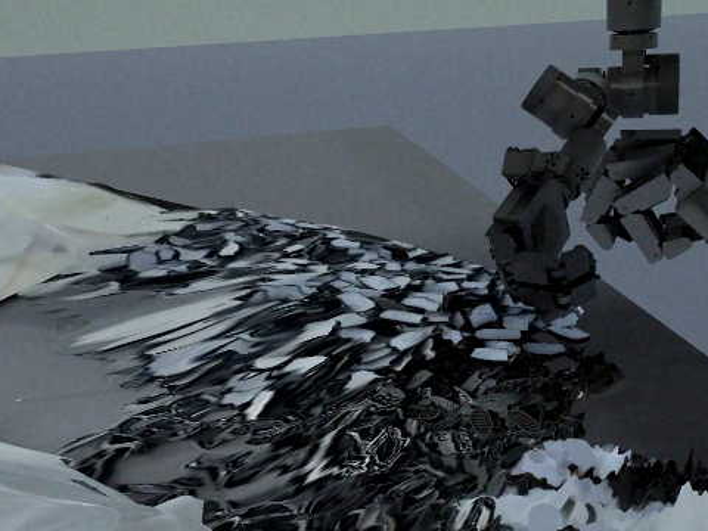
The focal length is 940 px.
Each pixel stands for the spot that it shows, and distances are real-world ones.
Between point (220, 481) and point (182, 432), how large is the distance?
0.359 ft

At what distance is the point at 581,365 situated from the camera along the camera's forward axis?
1213mm

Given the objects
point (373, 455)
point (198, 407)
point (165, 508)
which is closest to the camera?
point (165, 508)

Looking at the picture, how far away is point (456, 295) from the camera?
1.316 meters

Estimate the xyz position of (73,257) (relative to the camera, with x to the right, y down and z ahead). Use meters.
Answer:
(-0.466, -0.013, 1.565)

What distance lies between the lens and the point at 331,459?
39.02 inches

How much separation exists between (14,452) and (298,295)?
15.90 inches

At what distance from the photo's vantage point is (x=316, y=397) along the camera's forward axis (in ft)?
3.797

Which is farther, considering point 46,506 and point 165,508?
point 165,508

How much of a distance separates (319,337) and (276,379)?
0.251 feet

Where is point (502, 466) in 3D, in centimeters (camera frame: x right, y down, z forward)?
(15.8, 21.5, 100.2)

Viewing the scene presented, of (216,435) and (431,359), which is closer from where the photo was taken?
(216,435)

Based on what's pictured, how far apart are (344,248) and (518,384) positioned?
15.46 inches

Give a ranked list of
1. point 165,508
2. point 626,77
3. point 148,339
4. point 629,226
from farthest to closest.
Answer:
point 626,77 → point 148,339 → point 165,508 → point 629,226

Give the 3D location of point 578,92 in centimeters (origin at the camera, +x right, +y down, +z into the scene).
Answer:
(28.1, -21.6, 117.1)

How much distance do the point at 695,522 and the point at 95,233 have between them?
3.681 ft

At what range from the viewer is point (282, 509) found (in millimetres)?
948

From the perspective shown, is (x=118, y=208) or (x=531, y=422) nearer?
(x=531, y=422)

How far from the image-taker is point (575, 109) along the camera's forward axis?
1163mm

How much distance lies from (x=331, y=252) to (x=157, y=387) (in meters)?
0.365

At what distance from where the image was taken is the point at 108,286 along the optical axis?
1446 mm

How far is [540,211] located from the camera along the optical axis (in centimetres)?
103.7

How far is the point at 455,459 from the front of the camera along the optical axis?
1012mm
